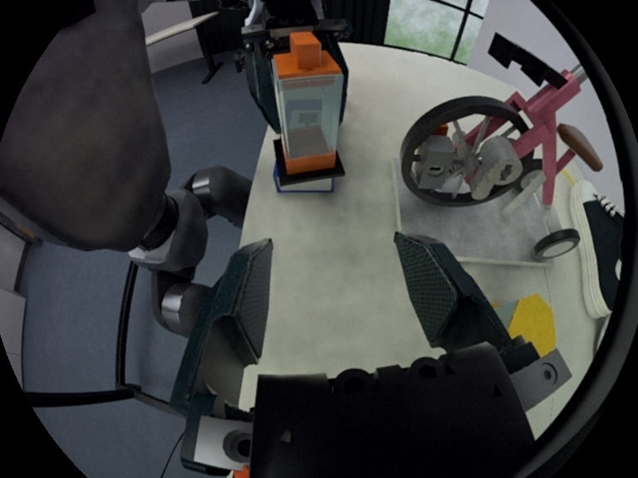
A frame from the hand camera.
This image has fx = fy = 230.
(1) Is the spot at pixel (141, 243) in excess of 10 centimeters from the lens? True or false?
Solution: true
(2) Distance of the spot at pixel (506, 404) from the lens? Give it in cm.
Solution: approximately 1.6 centimeters
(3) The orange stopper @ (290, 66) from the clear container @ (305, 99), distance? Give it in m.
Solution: approximately 0.020 meters
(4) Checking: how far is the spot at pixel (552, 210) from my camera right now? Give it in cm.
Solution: approximately 18.3 centimeters
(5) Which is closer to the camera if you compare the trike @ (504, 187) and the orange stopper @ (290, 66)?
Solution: the orange stopper
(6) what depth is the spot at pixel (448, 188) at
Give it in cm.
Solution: approximately 24.0 centimeters
